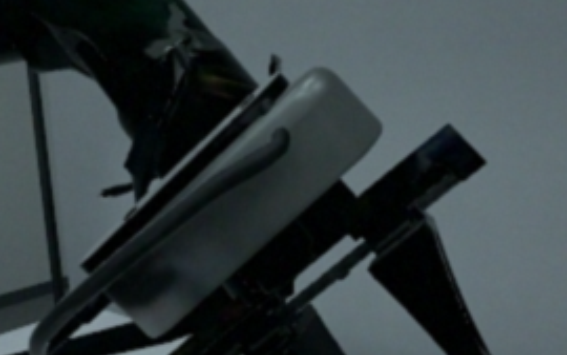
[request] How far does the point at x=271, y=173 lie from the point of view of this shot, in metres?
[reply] 0.147 m from the camera.
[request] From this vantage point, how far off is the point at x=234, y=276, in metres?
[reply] Approximately 0.209 m.
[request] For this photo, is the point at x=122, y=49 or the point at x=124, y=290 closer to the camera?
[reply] the point at x=124, y=290
